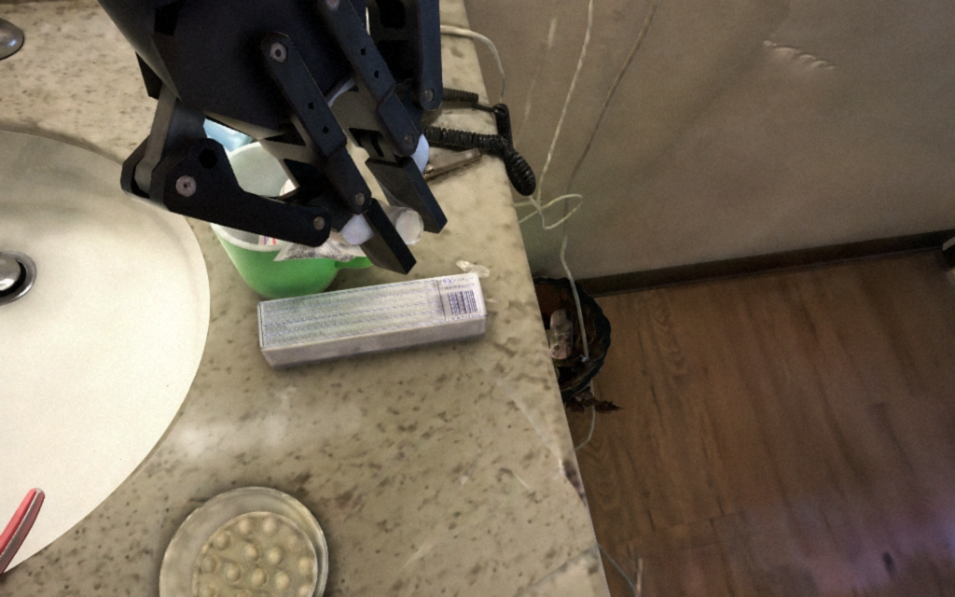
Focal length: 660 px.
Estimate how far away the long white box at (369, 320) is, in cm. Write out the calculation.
Real size ≈ 14.4 cm
Edges: (259, 336), (484, 304)
Size in pixels = sqrt((484 - 259)^2 + (336 - 304)^2) = 227 px
Distance from the camera = focal length * real size / size in pixels = 660 * 14.4 / 227 = 41.9 cm
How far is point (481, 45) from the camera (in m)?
0.702
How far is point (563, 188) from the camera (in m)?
1.008
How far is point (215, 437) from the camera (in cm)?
41.4
